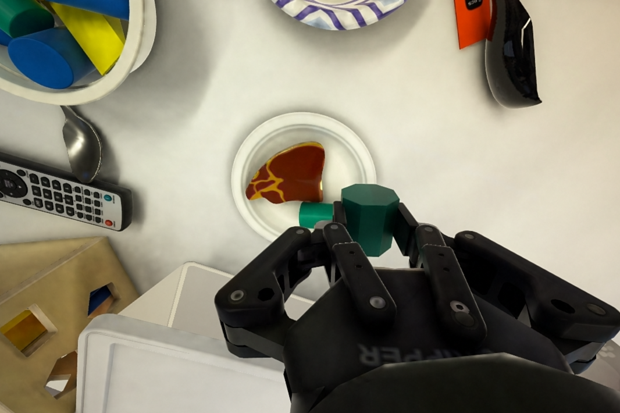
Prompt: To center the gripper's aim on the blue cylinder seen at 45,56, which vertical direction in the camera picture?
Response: up

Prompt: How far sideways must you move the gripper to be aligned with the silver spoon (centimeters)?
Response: left 27.6 cm

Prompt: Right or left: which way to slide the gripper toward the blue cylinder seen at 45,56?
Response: left

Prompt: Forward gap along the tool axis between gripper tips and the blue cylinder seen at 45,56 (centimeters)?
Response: approximately 1.4 cm

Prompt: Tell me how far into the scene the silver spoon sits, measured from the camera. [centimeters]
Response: approximately 22.7 cm

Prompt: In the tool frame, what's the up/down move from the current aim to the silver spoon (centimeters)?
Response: up 4.2 cm

